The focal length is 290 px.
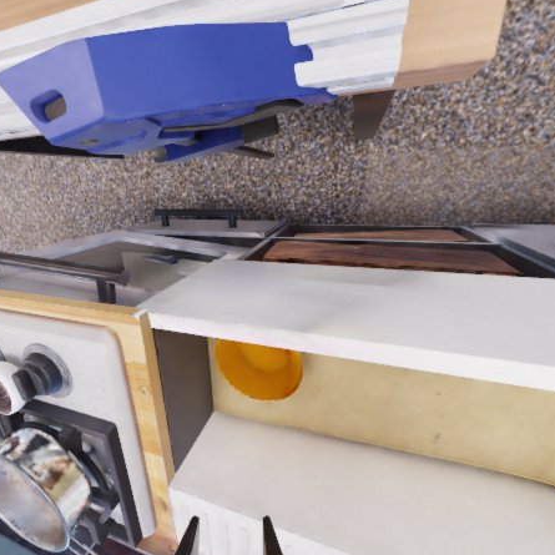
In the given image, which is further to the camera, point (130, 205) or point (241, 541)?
point (130, 205)

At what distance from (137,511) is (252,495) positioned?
105mm

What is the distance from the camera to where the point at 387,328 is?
0.18 meters

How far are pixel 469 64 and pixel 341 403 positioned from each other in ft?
0.83

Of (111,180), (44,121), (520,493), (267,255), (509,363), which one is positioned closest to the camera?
(44,121)

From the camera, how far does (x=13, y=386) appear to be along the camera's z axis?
0.634ft

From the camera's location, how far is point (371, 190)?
62.1 cm

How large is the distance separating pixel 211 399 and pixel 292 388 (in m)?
0.11

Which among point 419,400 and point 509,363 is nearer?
point 509,363

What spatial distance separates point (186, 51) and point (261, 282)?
17.9 centimetres

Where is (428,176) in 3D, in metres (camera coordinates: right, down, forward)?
(0.274, -0.188, 0.594)

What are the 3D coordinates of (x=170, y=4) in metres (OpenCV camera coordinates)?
(-0.042, -0.104, 0.109)

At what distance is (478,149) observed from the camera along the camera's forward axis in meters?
0.57

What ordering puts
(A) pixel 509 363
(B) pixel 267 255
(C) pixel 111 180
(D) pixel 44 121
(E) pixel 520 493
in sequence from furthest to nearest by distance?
1. (C) pixel 111 180
2. (B) pixel 267 255
3. (E) pixel 520 493
4. (A) pixel 509 363
5. (D) pixel 44 121

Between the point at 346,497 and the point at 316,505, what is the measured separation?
0.087 feet

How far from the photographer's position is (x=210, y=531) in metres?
0.23

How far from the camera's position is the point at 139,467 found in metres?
0.22

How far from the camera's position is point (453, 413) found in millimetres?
256

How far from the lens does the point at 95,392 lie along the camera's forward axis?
19.8cm

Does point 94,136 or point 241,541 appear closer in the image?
point 94,136

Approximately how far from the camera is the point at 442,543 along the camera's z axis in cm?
21.4

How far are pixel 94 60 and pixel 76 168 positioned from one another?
891 millimetres

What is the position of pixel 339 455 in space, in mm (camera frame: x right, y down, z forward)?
(54, 167, 274)
